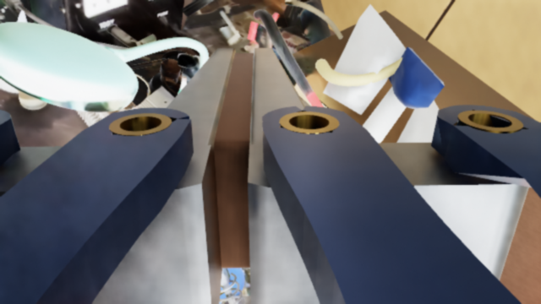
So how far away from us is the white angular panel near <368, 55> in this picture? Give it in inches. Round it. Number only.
19
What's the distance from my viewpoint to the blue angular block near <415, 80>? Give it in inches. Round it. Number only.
17
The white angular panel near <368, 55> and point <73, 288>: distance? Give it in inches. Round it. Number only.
19
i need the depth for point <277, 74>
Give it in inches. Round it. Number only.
3
